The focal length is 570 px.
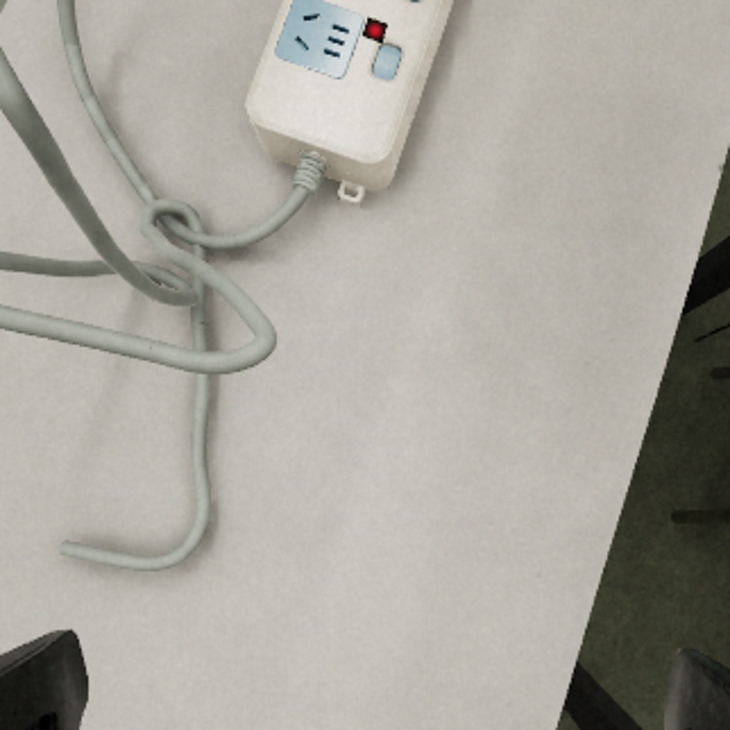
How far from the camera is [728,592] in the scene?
0.82 metres

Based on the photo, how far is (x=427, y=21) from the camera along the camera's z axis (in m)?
0.29

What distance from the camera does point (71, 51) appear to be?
1.010ft

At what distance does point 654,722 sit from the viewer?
0.78m

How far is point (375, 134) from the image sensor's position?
28.4 centimetres

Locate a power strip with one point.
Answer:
(332, 30)

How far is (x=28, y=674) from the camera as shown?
79 mm

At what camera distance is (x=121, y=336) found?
186 millimetres

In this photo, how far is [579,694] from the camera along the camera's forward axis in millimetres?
655
